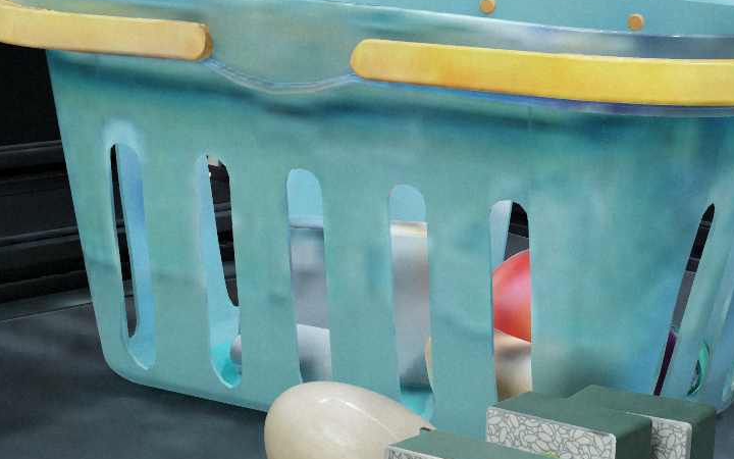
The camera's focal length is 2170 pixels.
**Question:** How far from the camera would you say the spot at pixel (487, 51) is? Reply in plain English.
**Answer:** Its depth is about 558 mm.

**Question:** Give the depth of the spot at pixel (645, 191) relative to the camera. Reply in plain English.
**Answer:** Its depth is about 576 mm.

**Question:** Identify the one closer to the camera: the spot at pixel (38, 360) or the spot at pixel (463, 307). Reply in plain English.
**Answer:** Looks like the spot at pixel (463, 307).

**Question:** I need to know which of the spot at pixel (226, 209) and the spot at pixel (564, 435) is farther from the camera. Reply in plain English.
**Answer:** It would be the spot at pixel (226, 209).

**Question:** How far does the camera sit from the spot at pixel (521, 98)? Reply in plain English.
**Answer:** 559 mm from the camera.

**Question:** How far apart, point to point, are the spot at pixel (564, 435) and the spot at pixel (645, 191)? Reply in plain English.
**Answer:** Somewhere around 78 mm.

